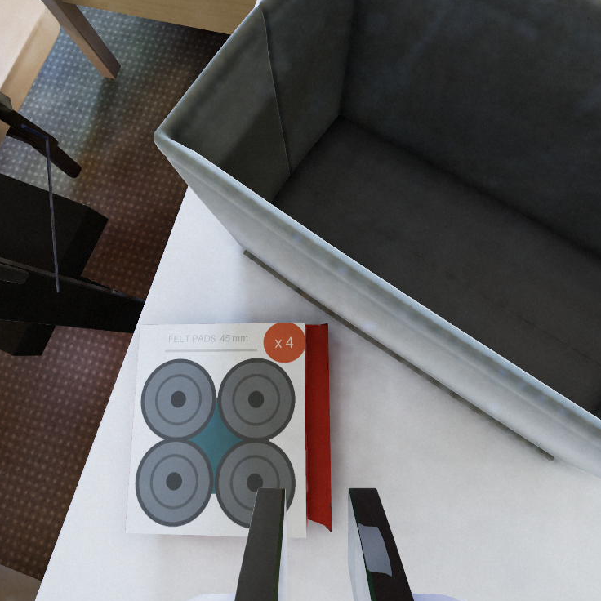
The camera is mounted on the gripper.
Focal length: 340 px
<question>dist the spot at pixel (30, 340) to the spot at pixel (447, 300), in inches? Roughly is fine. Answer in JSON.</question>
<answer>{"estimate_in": 43}</answer>
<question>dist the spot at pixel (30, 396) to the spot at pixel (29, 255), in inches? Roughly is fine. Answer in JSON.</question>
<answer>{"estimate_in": 18}</answer>
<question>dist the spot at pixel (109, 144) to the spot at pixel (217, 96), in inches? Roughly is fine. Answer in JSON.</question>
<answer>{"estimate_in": 52}</answer>
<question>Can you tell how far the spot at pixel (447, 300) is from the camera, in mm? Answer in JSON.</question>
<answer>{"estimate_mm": 242}</answer>
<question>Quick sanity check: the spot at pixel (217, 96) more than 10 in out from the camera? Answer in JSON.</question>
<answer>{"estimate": false}</answer>
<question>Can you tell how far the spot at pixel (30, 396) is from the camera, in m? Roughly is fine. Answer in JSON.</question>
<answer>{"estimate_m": 1.09}</answer>
